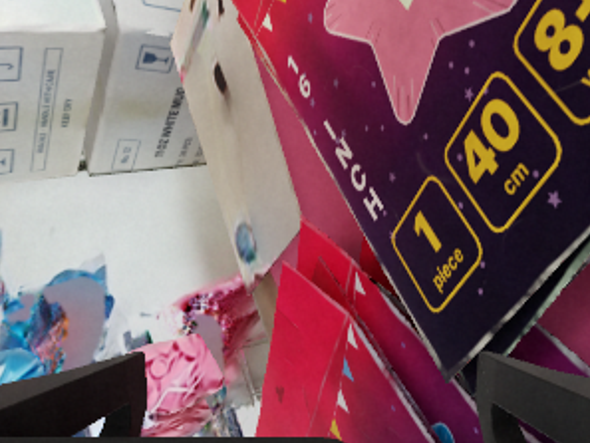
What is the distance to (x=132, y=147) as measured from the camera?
34.94 inches

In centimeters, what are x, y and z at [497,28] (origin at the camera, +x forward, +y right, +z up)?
(19.8, 5.9, 5.6)

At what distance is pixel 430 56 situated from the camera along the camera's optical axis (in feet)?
0.744

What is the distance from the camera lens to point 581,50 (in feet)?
0.572

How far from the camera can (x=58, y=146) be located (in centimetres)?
82.9

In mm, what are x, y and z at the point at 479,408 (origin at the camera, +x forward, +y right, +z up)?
(169, 44, -44)

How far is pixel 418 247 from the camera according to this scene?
9.79 inches

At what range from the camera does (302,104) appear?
1.010 ft

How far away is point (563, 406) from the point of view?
11.7cm

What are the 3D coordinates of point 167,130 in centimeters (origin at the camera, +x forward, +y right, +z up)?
(87.8, -15.9, 11.6)

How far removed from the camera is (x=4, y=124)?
0.759m

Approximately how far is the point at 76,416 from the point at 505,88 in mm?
143

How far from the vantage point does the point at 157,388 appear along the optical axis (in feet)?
2.235
